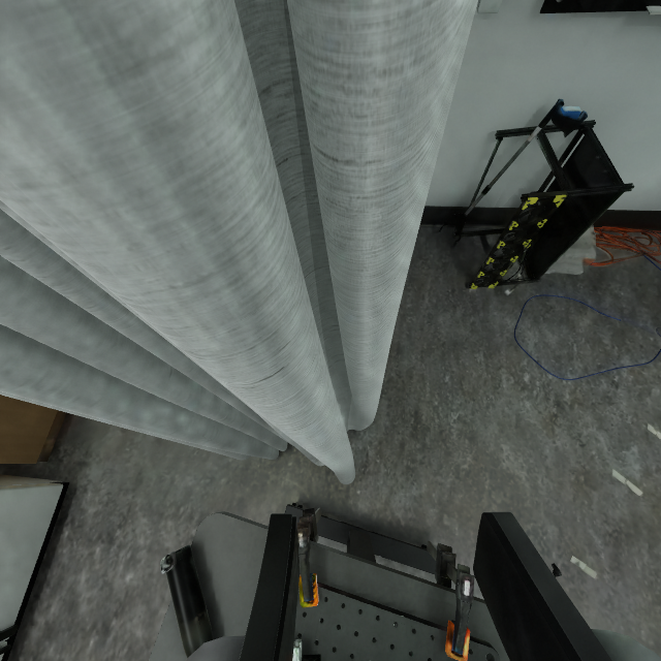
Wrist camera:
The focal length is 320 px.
[request] How long is a straight line from the fingertips to the point at x=62, y=365 (inches)?
[reply] 16.7 inches.
[request] How long is a straight line from the fingertips to the point at x=419, y=179 (inches)?
[reply] 5.4 inches.
[request] How long is a straight line from the fingertips to the point at x=308, y=432 (inches)?
[reply] 8.3 inches.
